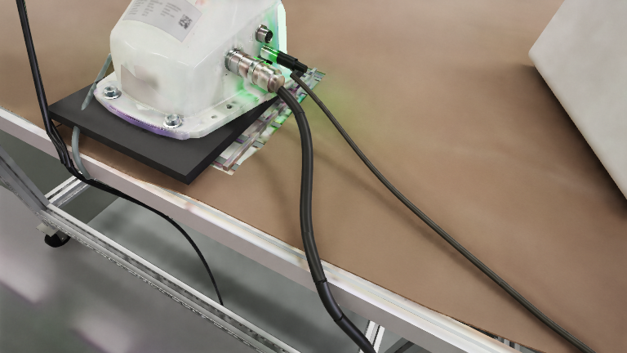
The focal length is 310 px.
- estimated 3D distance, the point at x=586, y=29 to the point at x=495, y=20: 30 centimeters
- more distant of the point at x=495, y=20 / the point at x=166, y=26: the point at x=495, y=20
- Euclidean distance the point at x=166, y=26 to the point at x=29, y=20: 34 centimeters
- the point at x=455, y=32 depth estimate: 60 centimeters
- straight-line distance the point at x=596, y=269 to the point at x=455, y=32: 49 centimeters
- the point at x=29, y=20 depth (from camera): 45 centimeters
